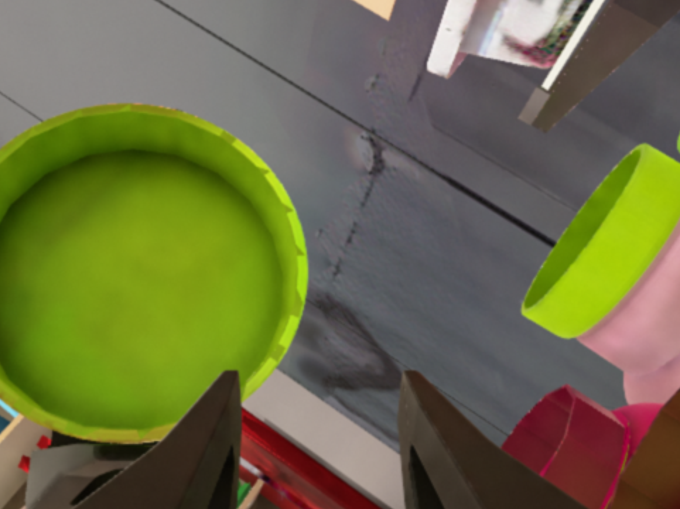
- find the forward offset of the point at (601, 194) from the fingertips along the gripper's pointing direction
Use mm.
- 188 millimeters
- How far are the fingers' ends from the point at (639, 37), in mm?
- 372 millimeters
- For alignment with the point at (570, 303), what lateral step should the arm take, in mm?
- Right by 102 millimeters
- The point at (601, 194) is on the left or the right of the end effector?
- Right
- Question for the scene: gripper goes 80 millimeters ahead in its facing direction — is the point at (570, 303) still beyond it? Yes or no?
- Yes
